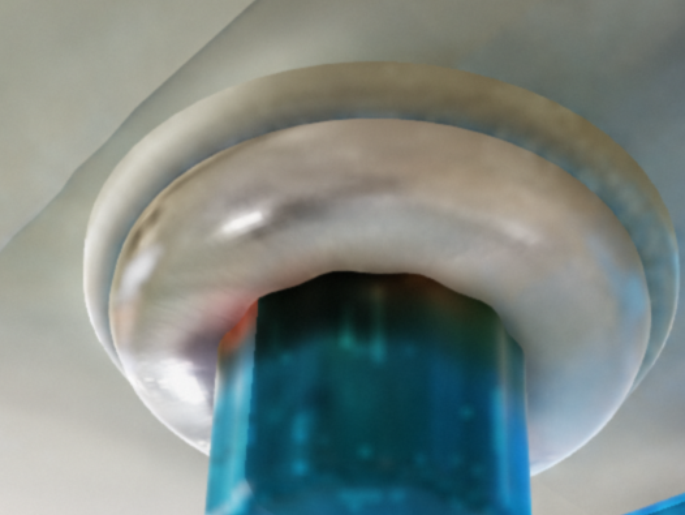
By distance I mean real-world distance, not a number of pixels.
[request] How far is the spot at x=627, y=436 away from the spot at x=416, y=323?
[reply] Approx. 0.056m.
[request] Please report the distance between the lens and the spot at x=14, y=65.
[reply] Approx. 0.112m.
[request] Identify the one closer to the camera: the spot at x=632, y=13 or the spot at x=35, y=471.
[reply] The spot at x=632, y=13.
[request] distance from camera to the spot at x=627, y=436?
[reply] Approx. 0.154m.
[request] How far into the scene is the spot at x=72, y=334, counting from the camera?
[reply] Approx. 0.144m.
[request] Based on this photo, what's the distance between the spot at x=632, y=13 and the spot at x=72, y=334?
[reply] Approx. 0.079m.
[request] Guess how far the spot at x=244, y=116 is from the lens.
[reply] Approx. 0.111m.
